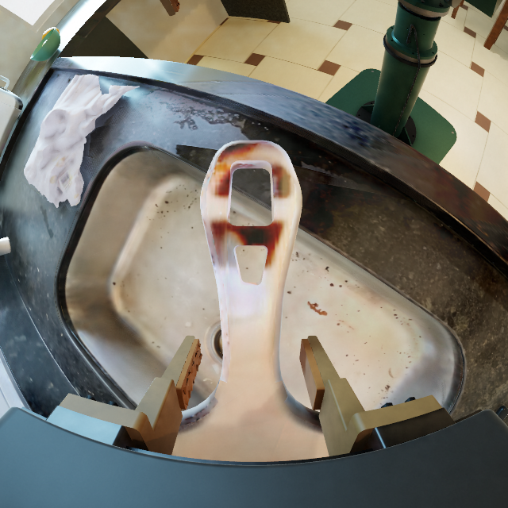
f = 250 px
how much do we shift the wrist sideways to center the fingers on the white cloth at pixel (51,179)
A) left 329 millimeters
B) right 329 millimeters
A
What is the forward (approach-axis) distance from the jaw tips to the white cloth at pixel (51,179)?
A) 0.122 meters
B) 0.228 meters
B
